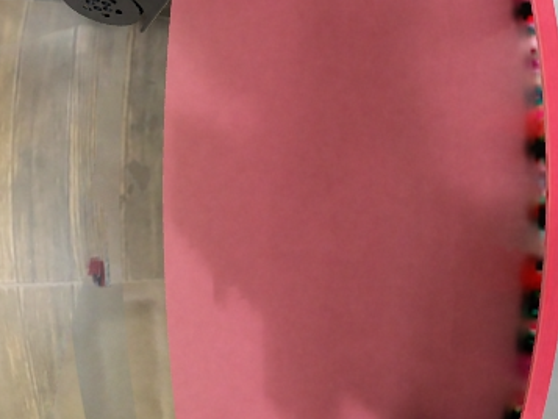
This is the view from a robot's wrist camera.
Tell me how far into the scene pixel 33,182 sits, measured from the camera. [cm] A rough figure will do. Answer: 75 cm
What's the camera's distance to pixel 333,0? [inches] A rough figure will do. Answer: 5 in
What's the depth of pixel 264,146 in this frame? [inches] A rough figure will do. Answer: 6 in
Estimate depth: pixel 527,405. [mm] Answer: 71 mm
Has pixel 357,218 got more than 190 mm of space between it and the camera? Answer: no
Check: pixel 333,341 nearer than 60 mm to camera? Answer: no
